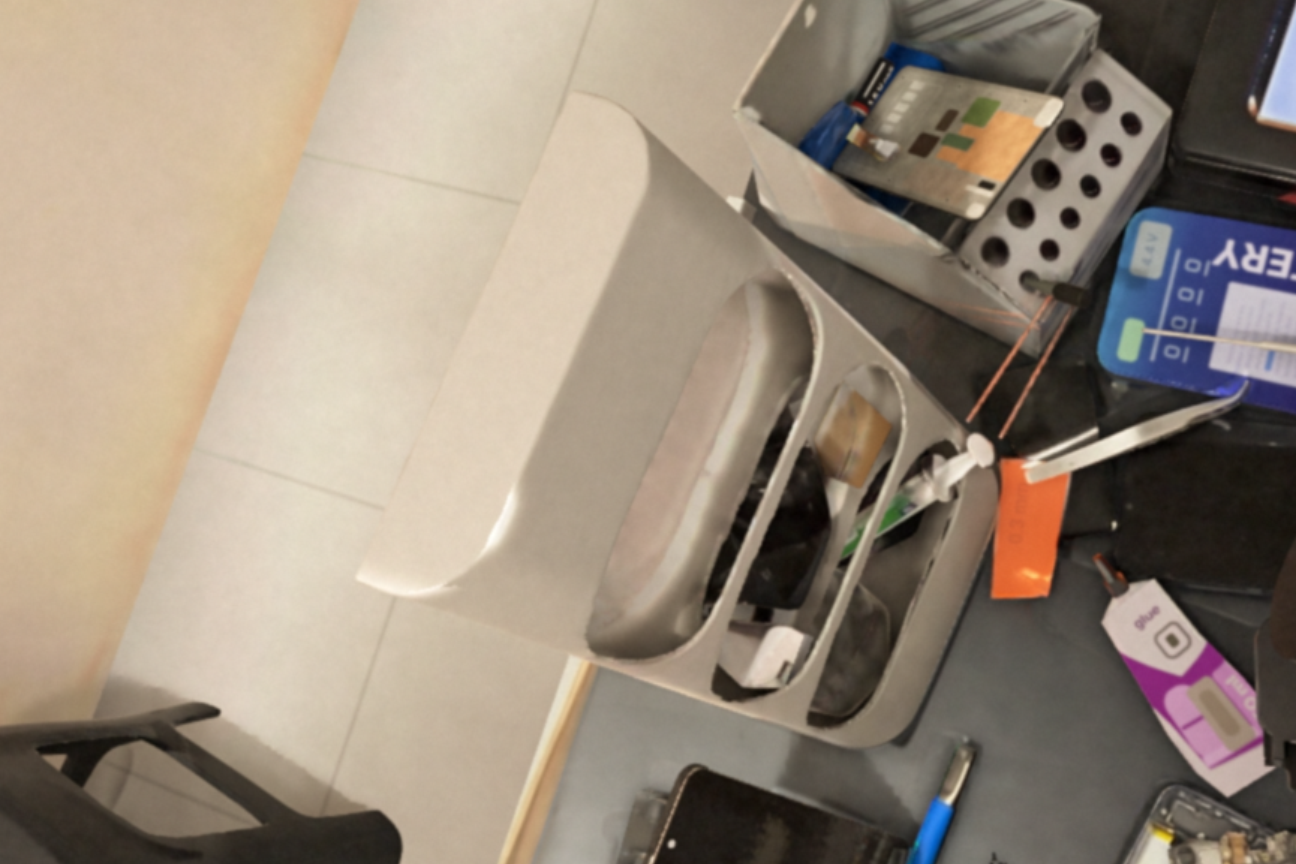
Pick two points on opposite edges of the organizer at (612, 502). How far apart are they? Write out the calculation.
Actual size ≈ 18.0 cm
Edges: (623, 672), (801, 269)
Size in the image = √((801 - 623)² + (672 - 269)²) = 441 px
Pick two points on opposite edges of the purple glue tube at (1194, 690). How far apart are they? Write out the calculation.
Actual size ≈ 10.6 cm
Edges: (1123, 596), (1259, 777)
Size in the image = √((1259 - 1123)² + (777 - 596)²) = 226 px
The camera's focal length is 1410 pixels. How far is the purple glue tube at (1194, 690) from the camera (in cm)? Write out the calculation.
Depth = focal length · actual size / size in the image = 1410 · 10.6 / 226 = 66.1 cm
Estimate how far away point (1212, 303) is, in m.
0.74
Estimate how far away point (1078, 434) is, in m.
0.75
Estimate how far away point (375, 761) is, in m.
1.63
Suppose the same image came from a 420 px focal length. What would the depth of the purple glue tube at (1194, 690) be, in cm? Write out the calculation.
Depth = focal length · actual size / size in the image = 420 · 10.6 / 226 = 19.7 cm
